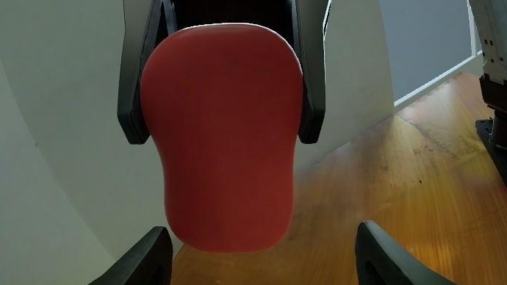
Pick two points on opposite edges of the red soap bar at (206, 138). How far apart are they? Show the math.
Physical span ≈ 4.4 cm
Opposite edges: (152, 138), (296, 138)
Apparent span = 296 - 152 = 144 px
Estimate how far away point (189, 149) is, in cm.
7.5
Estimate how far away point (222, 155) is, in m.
0.08
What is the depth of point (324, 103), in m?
0.07
